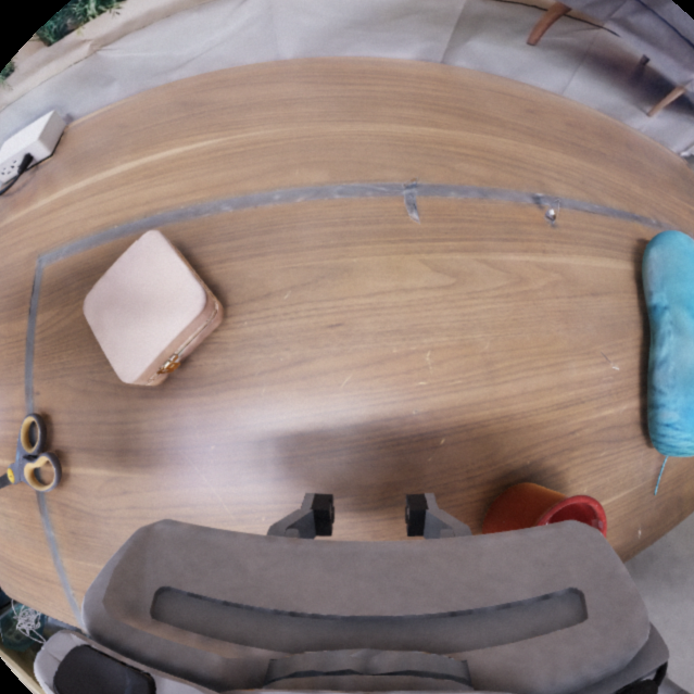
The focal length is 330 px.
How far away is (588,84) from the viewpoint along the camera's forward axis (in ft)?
1.05

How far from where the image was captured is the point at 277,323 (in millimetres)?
270

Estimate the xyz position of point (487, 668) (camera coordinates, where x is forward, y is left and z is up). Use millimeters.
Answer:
(48, -34, -83)

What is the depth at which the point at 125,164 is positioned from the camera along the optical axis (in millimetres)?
293

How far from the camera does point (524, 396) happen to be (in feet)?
0.89

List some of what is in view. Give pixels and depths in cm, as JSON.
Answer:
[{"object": "scissors", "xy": [24, 472], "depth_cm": 21.5}, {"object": "pink jewelry box", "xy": [158, 318], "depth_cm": 21.9}]

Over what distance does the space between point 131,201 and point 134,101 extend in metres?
0.22

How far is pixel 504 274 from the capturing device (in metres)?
0.29

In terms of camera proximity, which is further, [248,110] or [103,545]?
[248,110]

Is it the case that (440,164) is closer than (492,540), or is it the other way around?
(492,540)

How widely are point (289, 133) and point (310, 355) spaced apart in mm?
250

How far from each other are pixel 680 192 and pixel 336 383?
2.543ft

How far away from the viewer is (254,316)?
27.0 cm

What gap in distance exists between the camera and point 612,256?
0.30 meters

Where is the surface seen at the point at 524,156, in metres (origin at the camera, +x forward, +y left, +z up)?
(0.320, -0.216, 0.245)

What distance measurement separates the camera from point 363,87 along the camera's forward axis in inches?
12.76

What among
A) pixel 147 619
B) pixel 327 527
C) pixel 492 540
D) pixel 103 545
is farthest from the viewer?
pixel 103 545

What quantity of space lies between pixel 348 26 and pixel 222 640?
1.812 ft
